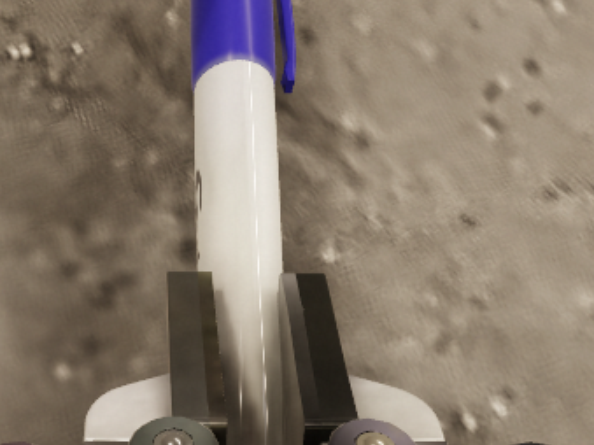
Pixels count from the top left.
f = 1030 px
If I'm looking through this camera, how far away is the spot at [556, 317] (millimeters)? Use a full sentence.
The z-distance from the camera to the spot at [556, 317] is 222 millimeters.

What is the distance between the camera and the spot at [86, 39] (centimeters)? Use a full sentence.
The camera sees the spot at [86, 39] at a depth of 23.5 centimeters.

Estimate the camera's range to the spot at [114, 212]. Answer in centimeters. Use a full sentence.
From where the picture was taken, the spot at [114, 212] is about 21.9 centimeters away.

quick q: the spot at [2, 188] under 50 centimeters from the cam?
Yes

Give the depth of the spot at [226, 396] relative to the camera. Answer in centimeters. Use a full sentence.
The range from the camera to the spot at [226, 396] is 16.5 centimeters.

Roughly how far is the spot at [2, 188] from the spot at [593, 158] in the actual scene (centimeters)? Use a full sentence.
Measured in 3D, the distance from the spot at [2, 188] to the spot at [593, 158] is 12.9 centimeters.

